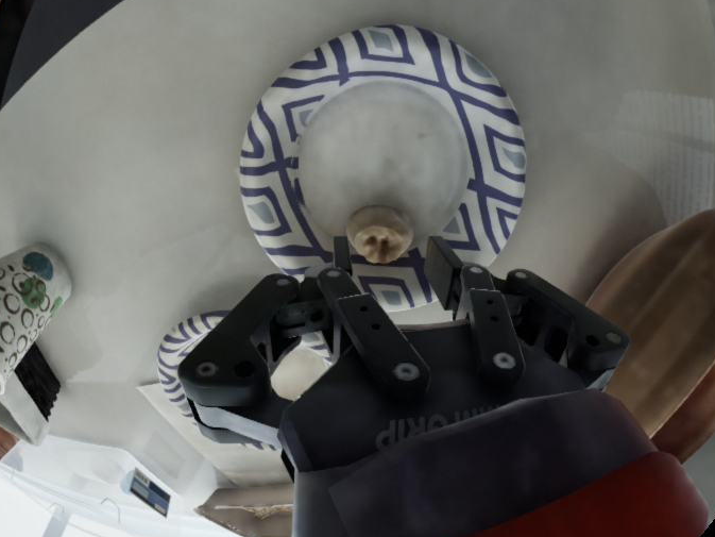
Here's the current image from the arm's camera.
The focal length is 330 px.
Prompt: In the gripper's frame, what is the left/right and up/down move toward pixel 323,13?
A: right by 3.2 centimetres / up by 12.7 centimetres
B: left by 3.2 centimetres / down by 12.7 centimetres
C: right by 3.2 centimetres / down by 12.7 centimetres
D: left by 3.2 centimetres / up by 12.7 centimetres
Response: D

Prompt: Where does pixel 705,205 sit laterally compared with the fingertips?
A: left by 37.7 centimetres
B: right by 37.7 centimetres
Response: B

Prompt: Seen from my wrist camera, is pixel 705,205 above or below my line, and how far?
A: up by 2.4 centimetres
B: down by 2.4 centimetres
Response: A

Prompt: From the camera, how far is pixel 323,13?
A: 22.6 centimetres
B: 16.0 centimetres
C: 11.4 centimetres
D: 8.1 centimetres
Response: B

Prompt: In the direction the gripper is pointing, how far off is pixel 705,205?
A: 1.4 centimetres
B: 3.0 centimetres
Response: B

